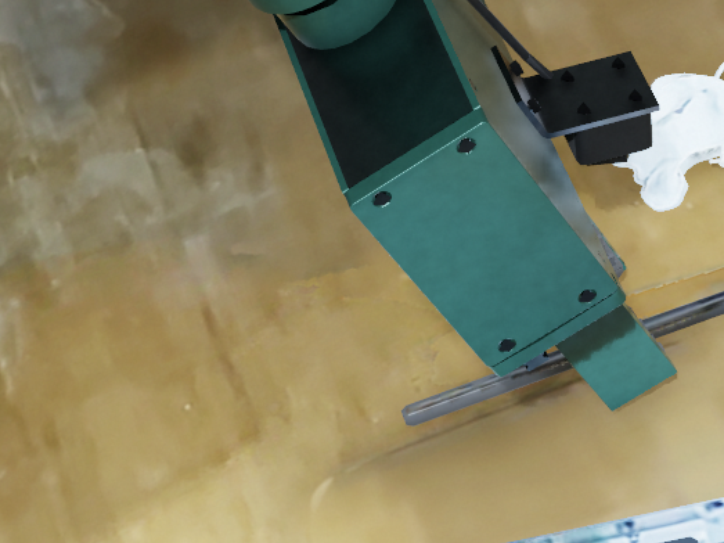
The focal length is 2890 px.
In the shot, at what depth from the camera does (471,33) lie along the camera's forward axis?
83.9 cm

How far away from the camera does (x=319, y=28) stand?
2.630 ft

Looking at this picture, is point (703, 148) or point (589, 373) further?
point (703, 148)

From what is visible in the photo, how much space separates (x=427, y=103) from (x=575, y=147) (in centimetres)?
10.1

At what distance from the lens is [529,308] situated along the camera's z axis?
0.81m

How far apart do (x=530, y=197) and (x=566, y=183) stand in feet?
0.20

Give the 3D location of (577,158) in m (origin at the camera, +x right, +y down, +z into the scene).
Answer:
(0.065, -0.034, 0.867)

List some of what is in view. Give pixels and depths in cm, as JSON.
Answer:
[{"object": "white crumpled cloth", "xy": [690, 133], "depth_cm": 98.7}]

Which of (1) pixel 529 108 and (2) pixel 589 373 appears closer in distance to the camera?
(1) pixel 529 108

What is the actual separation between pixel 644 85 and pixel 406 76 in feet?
0.35

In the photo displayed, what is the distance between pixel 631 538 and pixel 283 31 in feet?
0.61

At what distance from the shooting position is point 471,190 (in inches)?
30.52

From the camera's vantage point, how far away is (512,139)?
788 mm

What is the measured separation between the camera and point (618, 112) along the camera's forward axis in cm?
85.6

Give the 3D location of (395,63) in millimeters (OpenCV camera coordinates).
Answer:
(9, -57, 791)

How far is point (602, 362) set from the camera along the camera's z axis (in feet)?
2.96

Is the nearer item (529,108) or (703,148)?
(529,108)

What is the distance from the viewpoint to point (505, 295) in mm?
805
